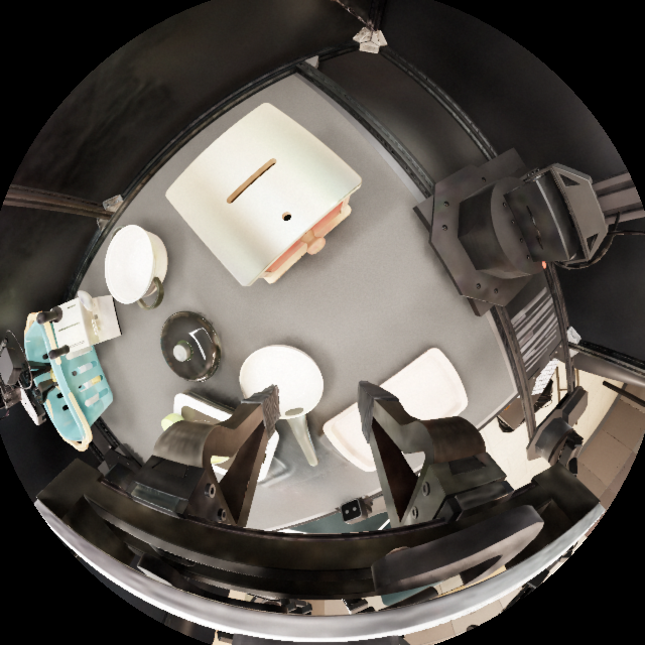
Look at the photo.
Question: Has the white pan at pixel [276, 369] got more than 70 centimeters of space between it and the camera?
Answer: Nope

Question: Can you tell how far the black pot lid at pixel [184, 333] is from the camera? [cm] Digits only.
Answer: 30.6

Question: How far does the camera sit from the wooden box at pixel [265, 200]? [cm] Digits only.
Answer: 18.8

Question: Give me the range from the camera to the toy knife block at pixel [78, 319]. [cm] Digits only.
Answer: 21.6

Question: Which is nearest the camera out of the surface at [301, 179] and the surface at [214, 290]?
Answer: surface at [301, 179]

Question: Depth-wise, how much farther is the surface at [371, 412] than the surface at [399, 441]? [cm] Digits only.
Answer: 3.0

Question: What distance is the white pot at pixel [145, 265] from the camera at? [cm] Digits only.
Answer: 30.2

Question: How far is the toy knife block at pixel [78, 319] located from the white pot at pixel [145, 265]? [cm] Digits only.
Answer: 14.6

